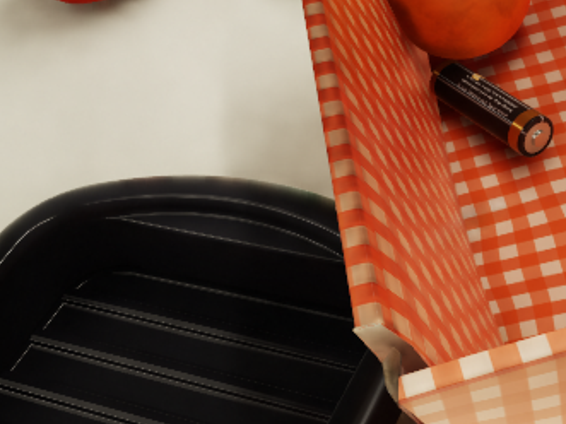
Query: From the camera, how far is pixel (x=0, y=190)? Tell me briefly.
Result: The depth is 43.9 centimeters.
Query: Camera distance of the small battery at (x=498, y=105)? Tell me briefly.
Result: I'd say 35.9 centimeters.
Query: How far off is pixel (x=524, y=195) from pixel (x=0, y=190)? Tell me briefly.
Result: About 20.2 centimeters apart.
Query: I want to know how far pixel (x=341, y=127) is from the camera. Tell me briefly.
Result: Pixel (x=341, y=127) sits about 24.8 centimeters away.
